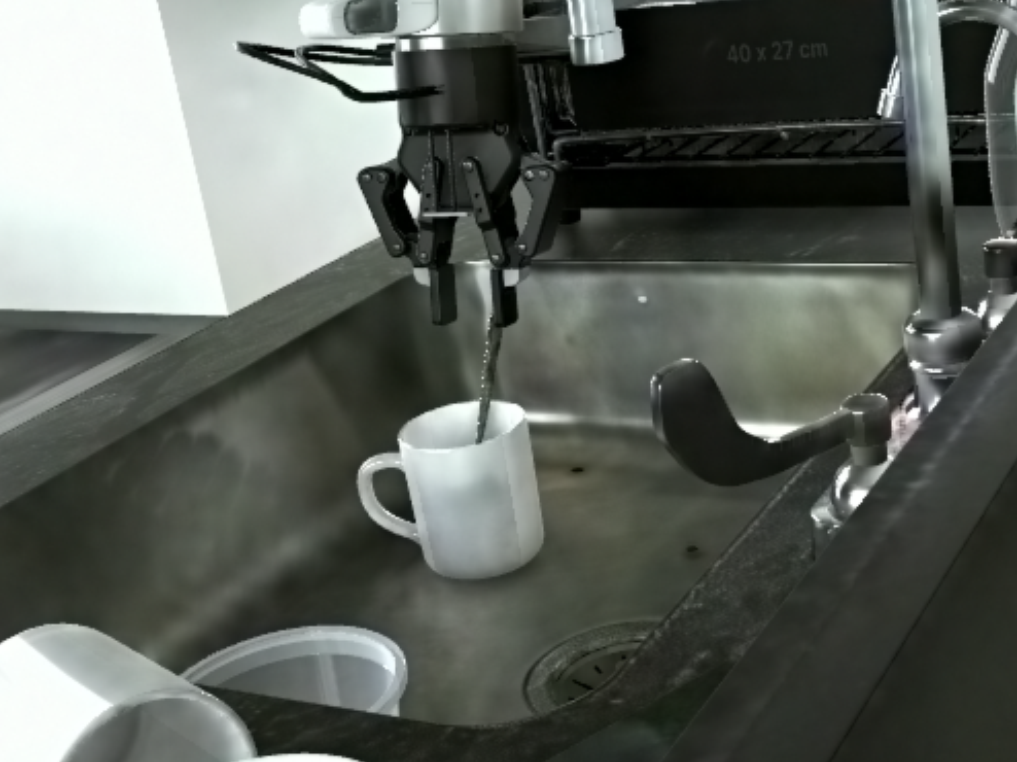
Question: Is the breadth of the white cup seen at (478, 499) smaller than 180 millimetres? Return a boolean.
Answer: True

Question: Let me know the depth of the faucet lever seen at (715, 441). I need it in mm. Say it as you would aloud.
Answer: Five hundred ninety-nine millimetres

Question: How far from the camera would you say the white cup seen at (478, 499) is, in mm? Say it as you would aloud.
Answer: Nine hundred eighty-seven millimetres

